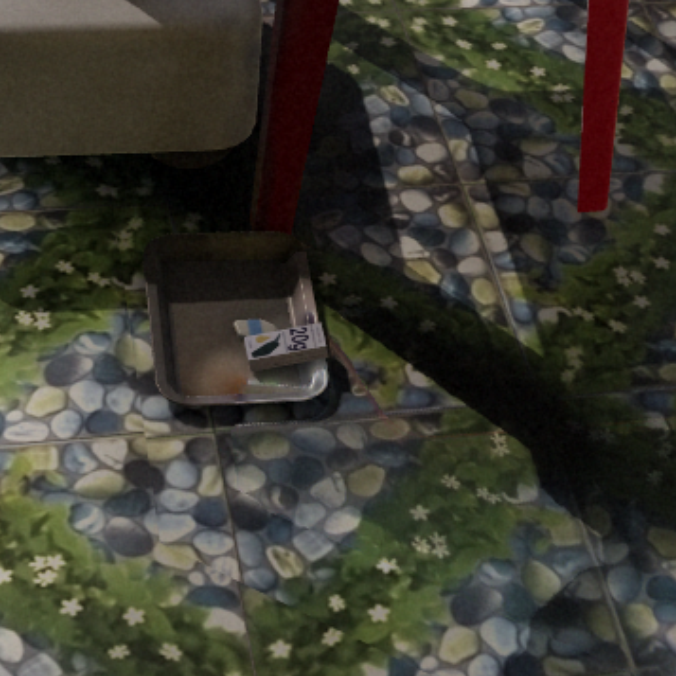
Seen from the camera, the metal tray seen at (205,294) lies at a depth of 7.8 ft.
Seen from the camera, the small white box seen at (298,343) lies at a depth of 7.5 ft.
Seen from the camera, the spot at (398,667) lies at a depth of 6.6 ft.
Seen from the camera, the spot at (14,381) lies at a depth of 7.4 ft.
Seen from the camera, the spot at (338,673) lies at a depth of 6.6 ft.
